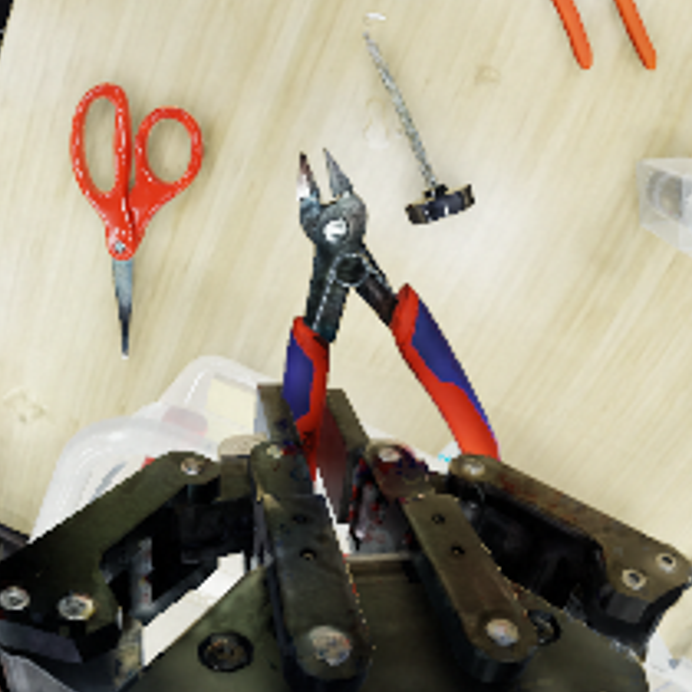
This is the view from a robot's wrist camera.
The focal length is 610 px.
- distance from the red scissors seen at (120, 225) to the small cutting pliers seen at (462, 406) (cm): 22.6
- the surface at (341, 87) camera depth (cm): 29.4
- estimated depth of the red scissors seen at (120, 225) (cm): 30.9
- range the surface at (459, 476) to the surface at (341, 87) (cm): 23.1
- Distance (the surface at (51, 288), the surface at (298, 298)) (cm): 14.9
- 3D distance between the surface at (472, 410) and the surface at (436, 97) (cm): 19.5
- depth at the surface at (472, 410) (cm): 16.4
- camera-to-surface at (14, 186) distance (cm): 30.7
